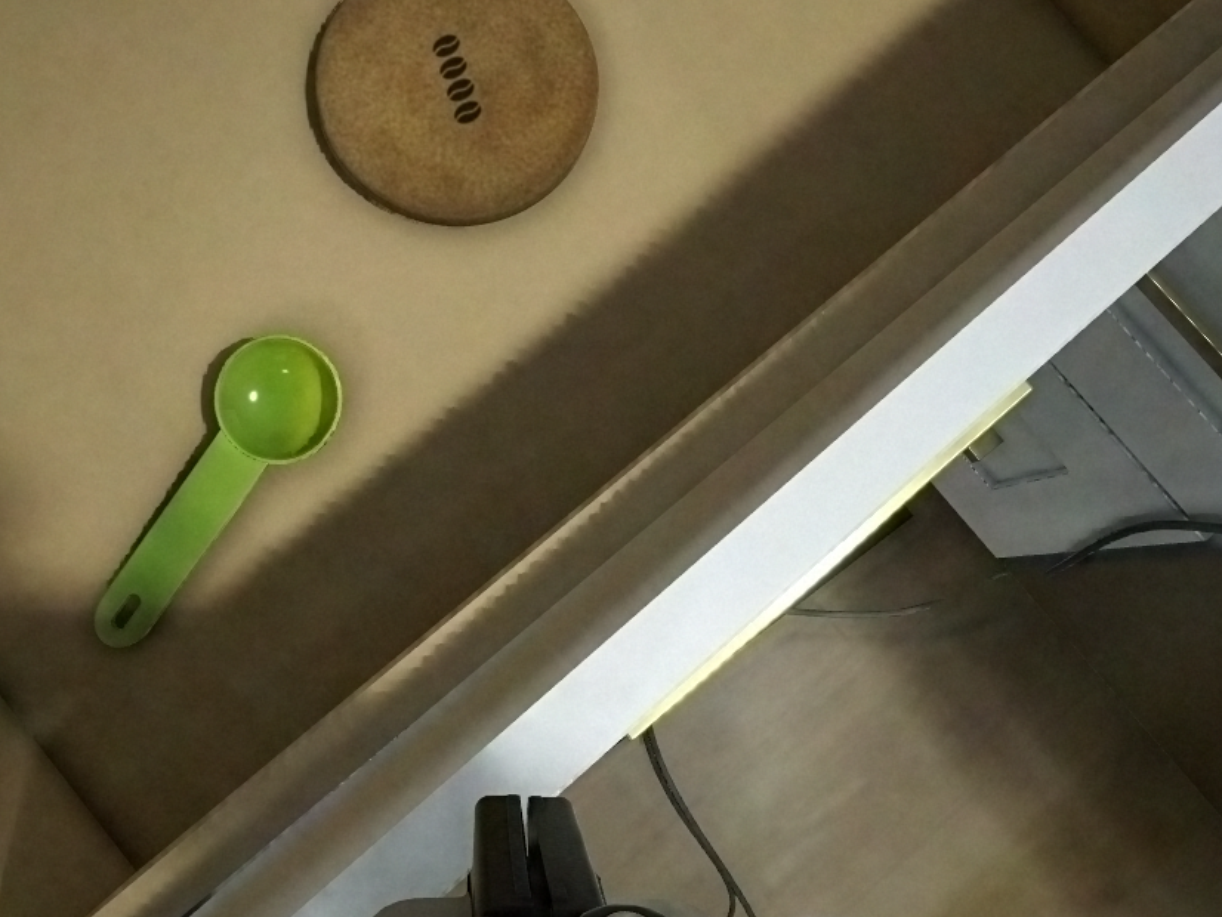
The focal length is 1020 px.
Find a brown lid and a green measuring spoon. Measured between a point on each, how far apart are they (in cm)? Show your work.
Brown lid: pixel (475, 62), depth ≈ 34.8 cm
Green measuring spoon: pixel (278, 398), depth ≈ 34.2 cm
Difference across the image ≈ 13.2 cm
Depth difference = 34.8 − 34.2 = 0.6 cm
Distance = √(difference across the image² + depth difference²) = √(13.2² + 0.6²) = 13.2 cm
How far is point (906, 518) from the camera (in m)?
1.08
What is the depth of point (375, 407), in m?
0.34
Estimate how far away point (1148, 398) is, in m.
0.63
